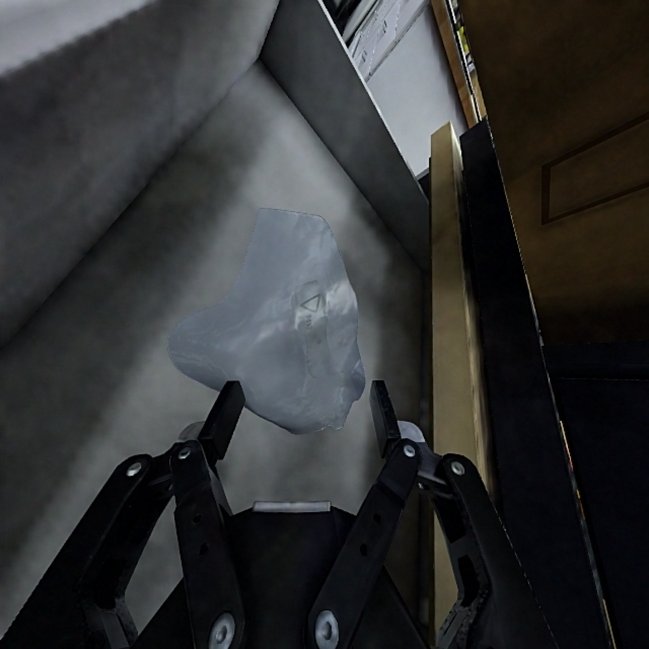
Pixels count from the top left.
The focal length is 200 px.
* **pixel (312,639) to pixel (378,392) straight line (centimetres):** 8.6
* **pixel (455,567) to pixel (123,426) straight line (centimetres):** 19.4
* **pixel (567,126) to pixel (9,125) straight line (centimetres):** 21.7
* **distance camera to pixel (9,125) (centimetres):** 5.9
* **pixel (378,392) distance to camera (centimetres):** 11.8
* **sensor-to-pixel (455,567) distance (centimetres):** 7.5
